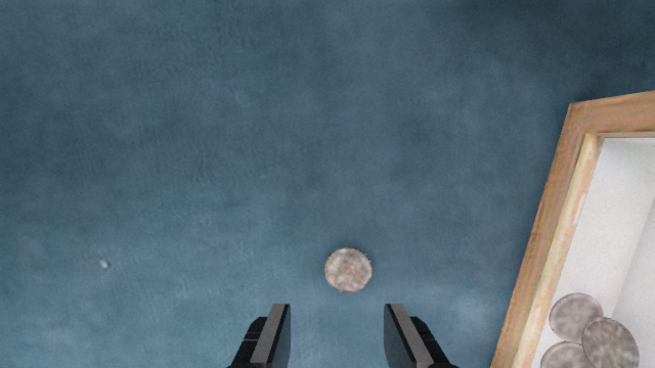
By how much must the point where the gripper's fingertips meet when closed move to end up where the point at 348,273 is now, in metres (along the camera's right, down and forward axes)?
(0.007, -0.013, 0.035)

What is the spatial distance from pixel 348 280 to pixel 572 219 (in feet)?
0.36

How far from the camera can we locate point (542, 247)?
0.14 meters

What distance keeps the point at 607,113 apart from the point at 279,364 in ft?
0.53

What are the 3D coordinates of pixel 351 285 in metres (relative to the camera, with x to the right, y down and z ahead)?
(0.013, 0.054, 0.152)

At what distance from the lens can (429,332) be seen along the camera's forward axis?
0.10m

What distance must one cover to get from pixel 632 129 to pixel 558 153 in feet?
0.11

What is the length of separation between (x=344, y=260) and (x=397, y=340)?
2.16 inches

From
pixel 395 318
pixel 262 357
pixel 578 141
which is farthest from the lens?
pixel 578 141

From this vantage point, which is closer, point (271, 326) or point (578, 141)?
point (271, 326)

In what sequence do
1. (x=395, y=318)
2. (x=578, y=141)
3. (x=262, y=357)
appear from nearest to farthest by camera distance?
(x=262, y=357)
(x=395, y=318)
(x=578, y=141)

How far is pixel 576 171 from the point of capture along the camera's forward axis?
131 millimetres

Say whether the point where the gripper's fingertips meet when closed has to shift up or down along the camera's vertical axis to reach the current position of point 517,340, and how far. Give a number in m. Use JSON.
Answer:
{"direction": "down", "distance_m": 0.019}

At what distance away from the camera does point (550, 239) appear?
13.7 centimetres

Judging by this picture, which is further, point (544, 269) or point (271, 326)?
point (544, 269)

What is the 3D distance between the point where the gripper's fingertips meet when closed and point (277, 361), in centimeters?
3.1

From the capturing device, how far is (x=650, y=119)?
10.4cm

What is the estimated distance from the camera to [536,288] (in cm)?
13.9

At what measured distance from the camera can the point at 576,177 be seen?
131 millimetres

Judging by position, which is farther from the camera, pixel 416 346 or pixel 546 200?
pixel 546 200

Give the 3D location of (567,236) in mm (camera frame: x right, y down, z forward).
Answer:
(112, 25, 135)

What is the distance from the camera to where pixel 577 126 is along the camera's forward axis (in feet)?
0.44

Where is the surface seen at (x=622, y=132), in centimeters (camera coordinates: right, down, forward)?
(11.5, -2.0, 11.3)

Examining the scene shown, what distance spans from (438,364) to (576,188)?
4.25 inches

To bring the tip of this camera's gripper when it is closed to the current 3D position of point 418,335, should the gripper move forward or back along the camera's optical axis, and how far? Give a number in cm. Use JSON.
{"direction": "back", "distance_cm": 2.0}

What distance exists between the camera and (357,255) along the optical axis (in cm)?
15.0
